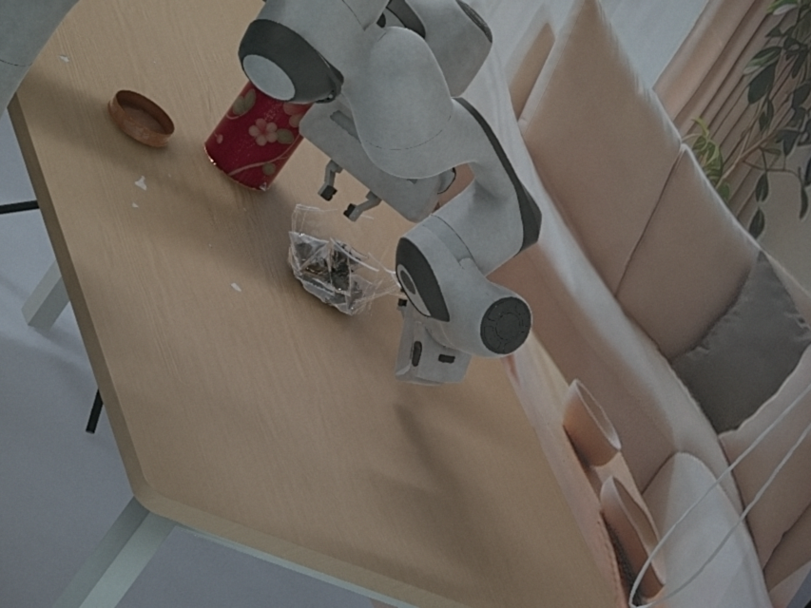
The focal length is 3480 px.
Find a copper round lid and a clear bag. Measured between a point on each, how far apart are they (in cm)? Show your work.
Copper round lid: at (148, 128), depth ≈ 443.8 cm
Clear bag: at (364, 237), depth ≈ 439.1 cm
Gap in the image plane ≈ 30.8 cm
Depth gap = 443.8 - 439.1 = 4.7 cm
Distance = sqrt(gap in the image plane^2 + depth gap^2) = sqrt(30.8^2 + 4.7^2) = 31.2 cm
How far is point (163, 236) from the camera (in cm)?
422.4
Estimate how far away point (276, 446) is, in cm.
396.8
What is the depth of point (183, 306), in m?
4.108
